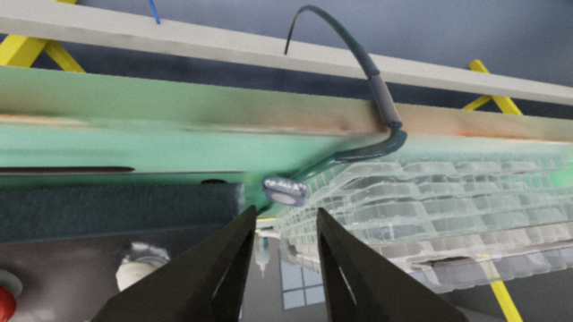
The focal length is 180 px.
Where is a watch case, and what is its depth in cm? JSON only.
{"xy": [284, 186], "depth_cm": 13.7}
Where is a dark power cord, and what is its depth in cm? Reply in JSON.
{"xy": [370, 71], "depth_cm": 11.6}
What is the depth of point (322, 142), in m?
0.107
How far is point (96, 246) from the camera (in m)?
0.105
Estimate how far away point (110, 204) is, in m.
0.110
